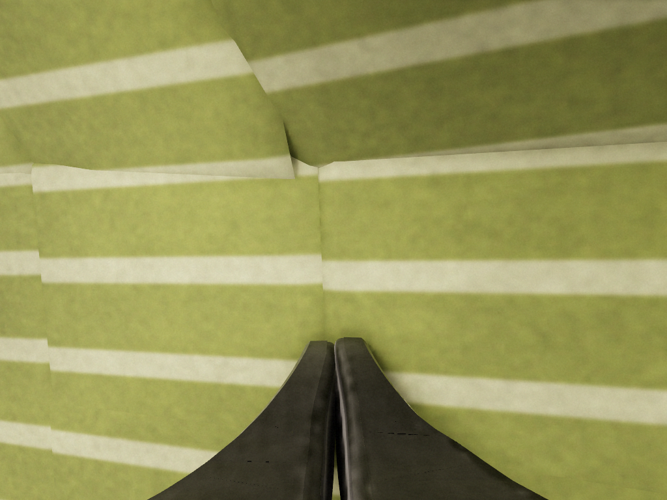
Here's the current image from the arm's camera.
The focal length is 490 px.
The camera is separated from the surface at [299, 441] by 0.070m.
Between the surface at [299, 397] and the surface at [622, 68], the distance is 0.080m.
The surface at [94, 318] has a depth from the camera of 0.136m.
As far as I can tell, the surface at [462, 94] is 0.095m from the camera.
Between the surface at [622, 68] and the surface at [234, 303], the greater distance from the camera belongs to the surface at [234, 303].
The surface at [322, 384] lies at roughly 0.089m from the camera.
The surface at [94, 318] lies at a distance from the surface at [462, 94] of about 0.111m.
